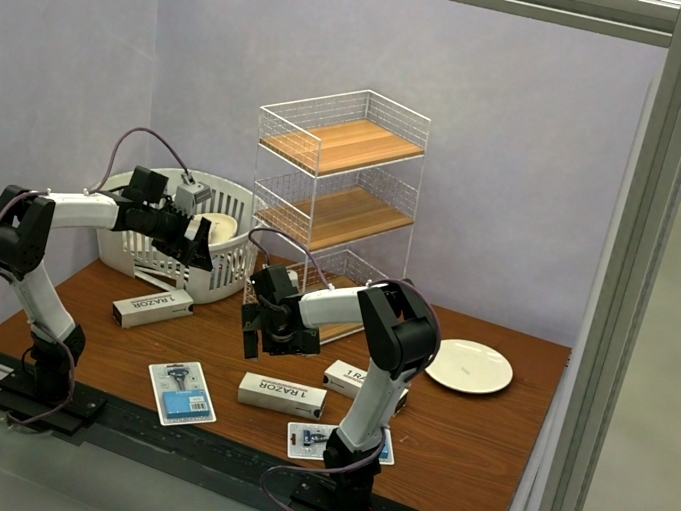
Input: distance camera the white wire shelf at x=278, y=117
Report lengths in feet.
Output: 6.6 ft
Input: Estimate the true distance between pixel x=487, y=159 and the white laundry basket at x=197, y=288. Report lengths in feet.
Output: 2.3 ft
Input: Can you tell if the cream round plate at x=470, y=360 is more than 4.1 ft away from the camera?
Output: yes
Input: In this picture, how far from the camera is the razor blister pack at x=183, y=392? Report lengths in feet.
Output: 6.4 ft
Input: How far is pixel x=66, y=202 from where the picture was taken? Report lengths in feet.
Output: 5.6 ft
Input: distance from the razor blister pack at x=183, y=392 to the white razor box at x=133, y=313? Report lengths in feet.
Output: 0.9 ft
